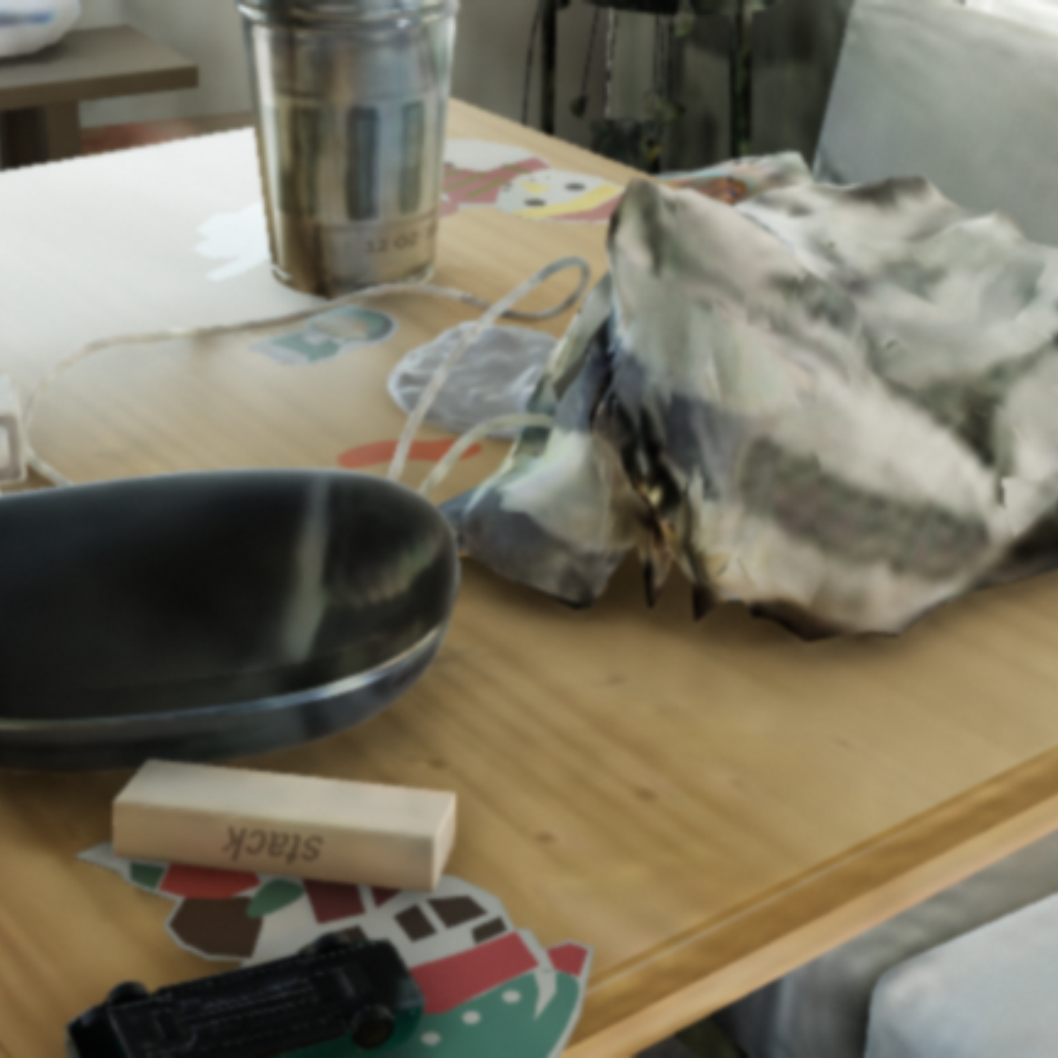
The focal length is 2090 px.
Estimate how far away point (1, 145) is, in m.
2.366
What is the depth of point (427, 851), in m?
0.470
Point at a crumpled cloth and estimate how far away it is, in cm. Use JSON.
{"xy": [877, 407], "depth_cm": 58.3}
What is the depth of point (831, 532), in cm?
56.6
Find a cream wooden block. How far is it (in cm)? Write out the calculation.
Pixel: (255, 841)
Edge pixels: (112, 806), (452, 843)
Size in the image = sqrt((452 - 112)^2 + (843 - 806)^2) = 342 px
Physical size ≈ 7.8 cm
Depth = focal length * physical size / size in the image = 2090 * 7.8 / 342 = 47.7 cm
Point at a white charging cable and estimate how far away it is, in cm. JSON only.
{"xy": [417, 412], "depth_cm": 66.9}
